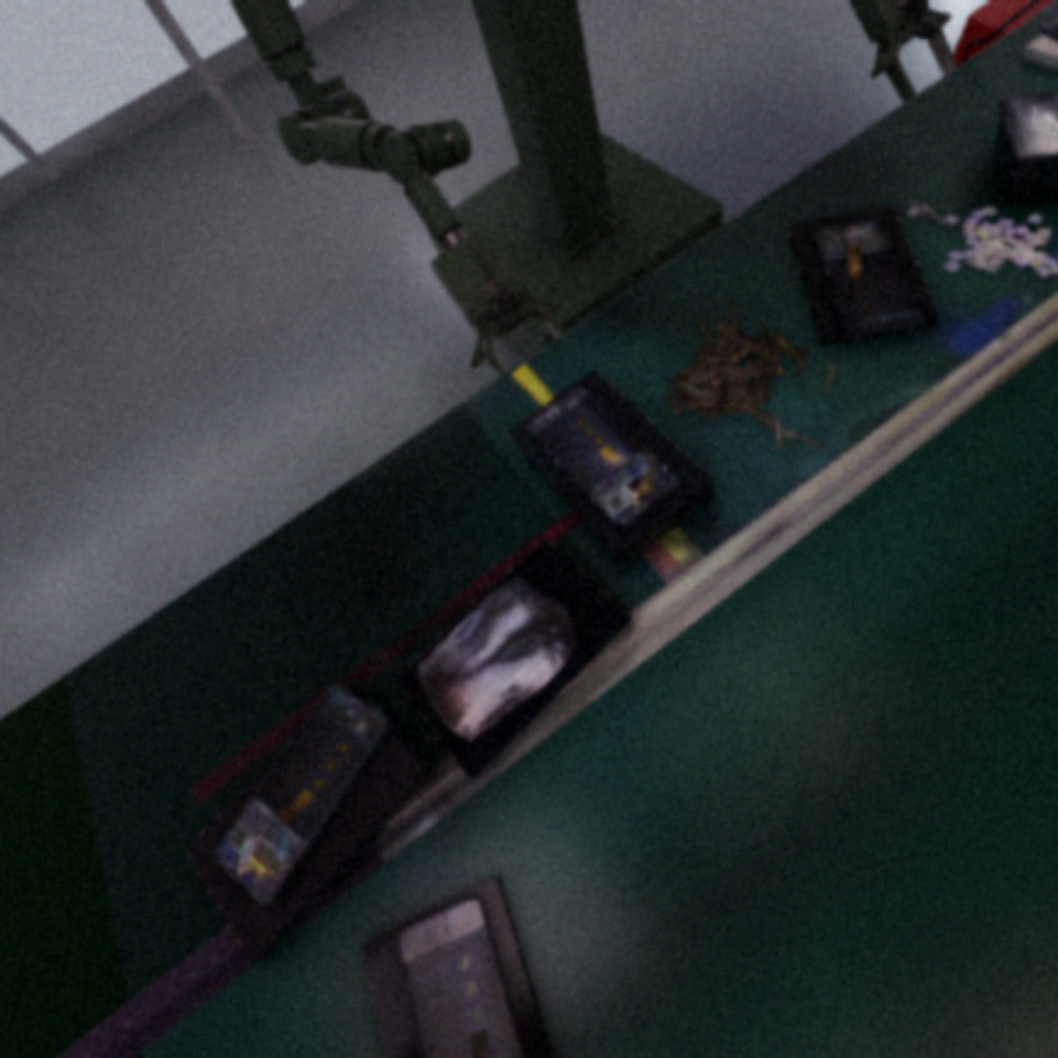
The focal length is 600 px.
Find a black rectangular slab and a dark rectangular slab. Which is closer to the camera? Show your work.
Black rectangular slab: pixel (868, 260), depth ≈ 68.8 cm
Dark rectangular slab: pixel (466, 990), depth ≈ 45.6 cm
Depths: 45.6 < 68.8
Closer to the camera: dark rectangular slab
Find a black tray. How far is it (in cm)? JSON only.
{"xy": [397, 772], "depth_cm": 52.6}
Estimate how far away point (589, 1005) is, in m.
0.45
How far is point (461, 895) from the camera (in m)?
0.49
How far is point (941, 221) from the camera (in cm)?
70.3
